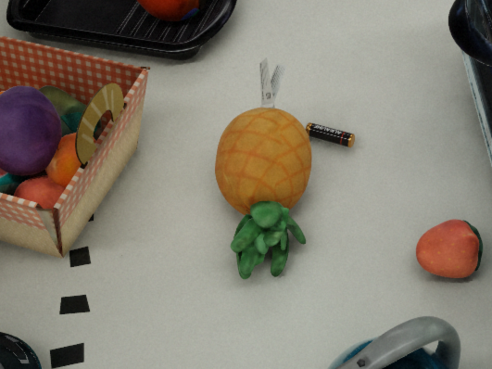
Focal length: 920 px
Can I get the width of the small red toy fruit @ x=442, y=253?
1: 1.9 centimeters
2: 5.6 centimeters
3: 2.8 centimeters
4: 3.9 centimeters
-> 2
